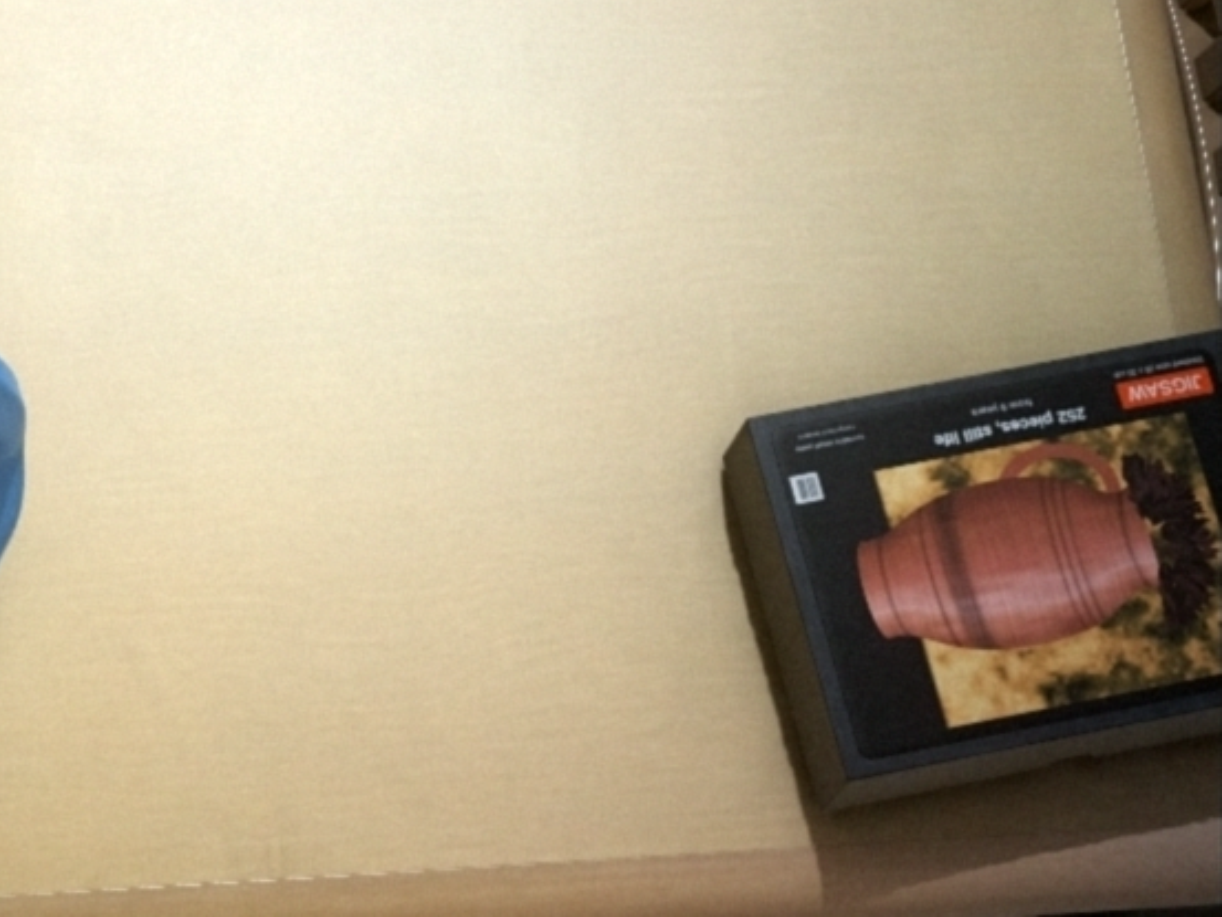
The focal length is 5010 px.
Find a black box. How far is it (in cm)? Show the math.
Pixel: (1035, 573)
Edge pixels: (968, 375), (1042, 766)
Apparent span = sqrt((1042 - 968)^2 + (766 - 375)^2) = 398 px
Real span: about 15.1 cm
Depth = focal length * real span / apparent span = 5010 * 15.1 / 398 = 190.1 cm
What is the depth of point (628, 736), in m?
1.908
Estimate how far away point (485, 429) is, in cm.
194.8
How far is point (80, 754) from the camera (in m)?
1.887
